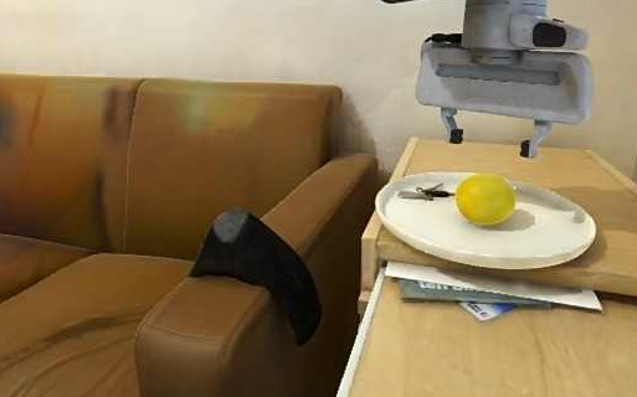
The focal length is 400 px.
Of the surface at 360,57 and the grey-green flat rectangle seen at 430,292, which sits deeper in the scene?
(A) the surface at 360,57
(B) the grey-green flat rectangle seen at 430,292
A
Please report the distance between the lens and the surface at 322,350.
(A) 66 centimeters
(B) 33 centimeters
A
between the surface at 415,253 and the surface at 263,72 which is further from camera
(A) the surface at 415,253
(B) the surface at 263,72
B
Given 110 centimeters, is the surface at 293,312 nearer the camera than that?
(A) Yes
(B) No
A
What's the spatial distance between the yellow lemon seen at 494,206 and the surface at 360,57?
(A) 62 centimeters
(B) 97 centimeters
A
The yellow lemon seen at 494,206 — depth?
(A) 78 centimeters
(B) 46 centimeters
B
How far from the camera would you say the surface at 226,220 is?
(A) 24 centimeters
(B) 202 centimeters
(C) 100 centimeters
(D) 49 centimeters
D
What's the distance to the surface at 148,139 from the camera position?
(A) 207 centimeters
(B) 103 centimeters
B
